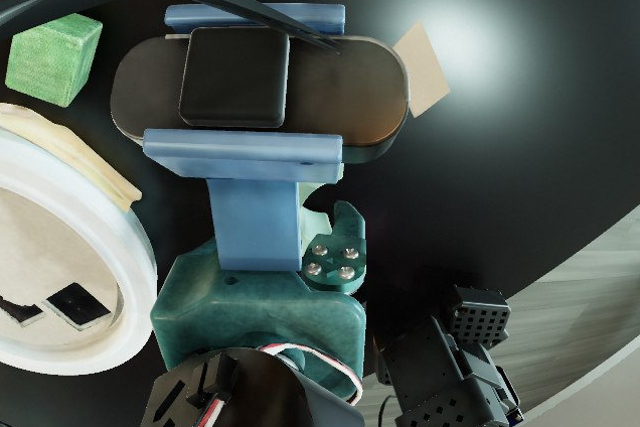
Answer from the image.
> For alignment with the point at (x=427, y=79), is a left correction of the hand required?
No.
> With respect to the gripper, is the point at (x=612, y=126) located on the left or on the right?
Pretty sure it's right.
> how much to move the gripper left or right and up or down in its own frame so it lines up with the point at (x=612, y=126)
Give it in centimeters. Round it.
It's 21 centimeters right and 3 centimeters up.
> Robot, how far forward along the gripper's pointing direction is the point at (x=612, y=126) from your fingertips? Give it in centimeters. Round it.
5 centimeters along the approach axis.
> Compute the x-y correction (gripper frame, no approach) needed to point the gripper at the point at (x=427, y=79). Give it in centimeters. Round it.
Move 6 centimeters right and 6 centimeters up.
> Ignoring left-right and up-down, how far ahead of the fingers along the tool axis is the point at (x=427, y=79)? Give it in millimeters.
That'd be 13 millimeters.
